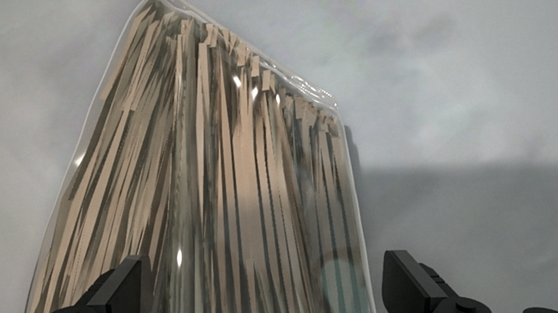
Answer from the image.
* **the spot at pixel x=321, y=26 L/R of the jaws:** right
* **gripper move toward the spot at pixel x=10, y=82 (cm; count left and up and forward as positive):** [11, 7, 4]
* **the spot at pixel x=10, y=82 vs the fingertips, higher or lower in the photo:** higher
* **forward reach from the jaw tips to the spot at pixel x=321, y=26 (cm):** 5
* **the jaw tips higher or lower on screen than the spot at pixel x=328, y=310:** higher
